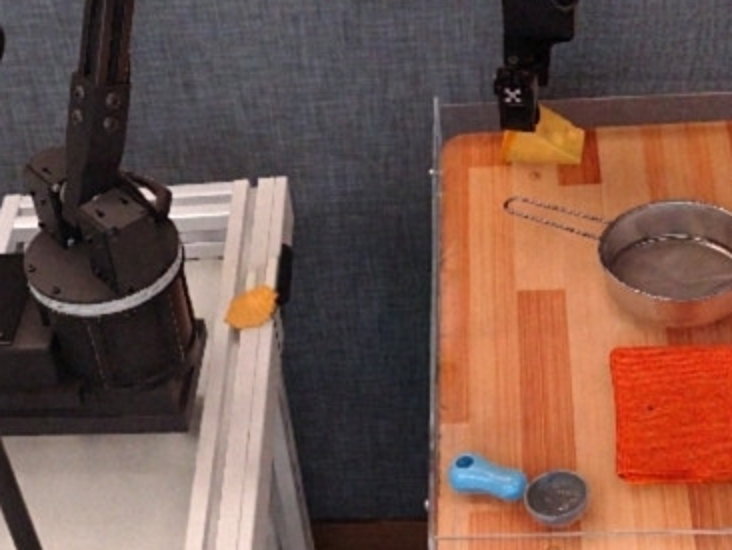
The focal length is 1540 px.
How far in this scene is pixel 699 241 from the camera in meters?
1.026

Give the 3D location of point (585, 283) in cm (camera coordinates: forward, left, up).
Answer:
(100.7, -14.2, -0.6)

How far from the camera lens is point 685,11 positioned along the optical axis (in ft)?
3.755

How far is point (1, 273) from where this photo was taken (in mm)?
957

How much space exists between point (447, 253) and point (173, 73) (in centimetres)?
29.3

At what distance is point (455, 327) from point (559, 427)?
110mm

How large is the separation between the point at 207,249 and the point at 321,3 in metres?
0.201

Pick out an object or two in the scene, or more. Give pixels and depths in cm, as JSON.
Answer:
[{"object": "orange napkin", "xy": [675, 419], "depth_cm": 89.9}, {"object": "silver metal saucepan", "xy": [703, 277], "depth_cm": 100.0}]

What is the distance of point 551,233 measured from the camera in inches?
41.31

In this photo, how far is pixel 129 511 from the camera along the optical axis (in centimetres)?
95.1

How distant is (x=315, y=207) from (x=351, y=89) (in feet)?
0.394

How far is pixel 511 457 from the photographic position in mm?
897

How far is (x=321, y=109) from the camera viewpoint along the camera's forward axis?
1215 millimetres

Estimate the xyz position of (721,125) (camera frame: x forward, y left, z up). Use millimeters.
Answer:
(1124, -254, 107)

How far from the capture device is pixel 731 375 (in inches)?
36.22
